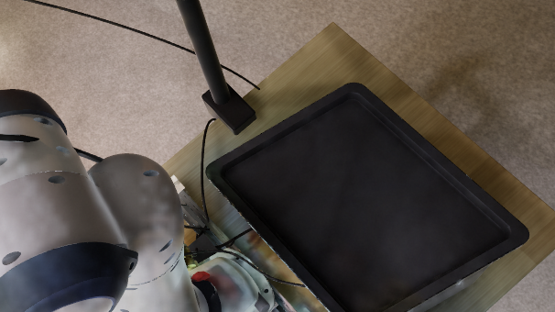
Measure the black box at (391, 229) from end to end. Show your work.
Actual span ≈ 38.8 cm
Edges: (288, 117), (451, 295)
Span in pixels = sqrt((451 - 288)^2 + (295 - 117)^2) = 241 px
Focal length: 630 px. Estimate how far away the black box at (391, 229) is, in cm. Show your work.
Depth = focal length * actual span / span in pixels = 630 * 38.8 / 241 = 101.4 cm
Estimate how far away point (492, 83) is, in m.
1.94
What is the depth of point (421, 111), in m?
1.22
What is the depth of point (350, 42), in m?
1.30
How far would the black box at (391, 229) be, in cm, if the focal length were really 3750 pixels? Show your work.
Depth = focal length * actual span / span in pixels = 3750 * 38.8 / 241 = 603.7 cm
